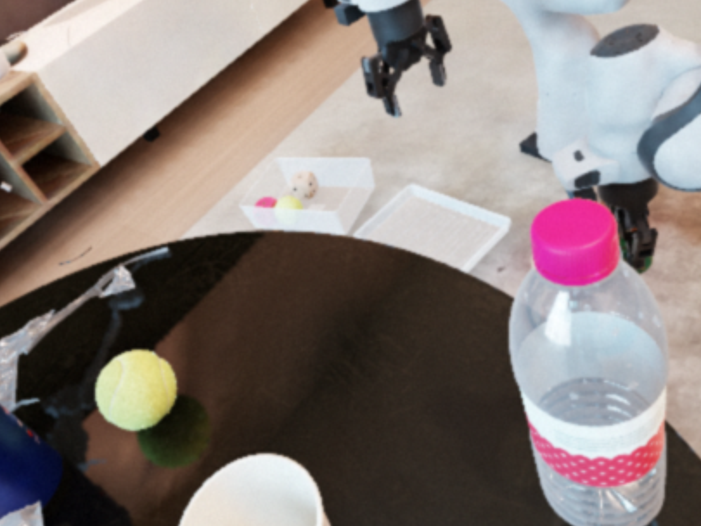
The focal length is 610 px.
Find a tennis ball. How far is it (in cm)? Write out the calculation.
Pixel: (146, 376)
Endpoints: (109, 362), (163, 416)
Span in pixels = sqrt((163 - 109)**2 + (416 - 362)**2) = 76 px
True span ~ 6.0 cm
Distance from the camera = focal length * true span / span in pixels = 610 * 6.0 / 76 = 48.2 cm
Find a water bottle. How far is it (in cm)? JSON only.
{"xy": [589, 450], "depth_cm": 27.3}
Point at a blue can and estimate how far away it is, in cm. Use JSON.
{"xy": [18, 474], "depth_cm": 44.8}
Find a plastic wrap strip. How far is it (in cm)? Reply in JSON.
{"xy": [4, 388], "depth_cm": 50.9}
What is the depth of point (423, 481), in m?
0.391
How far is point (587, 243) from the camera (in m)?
0.214
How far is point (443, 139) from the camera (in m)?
1.395
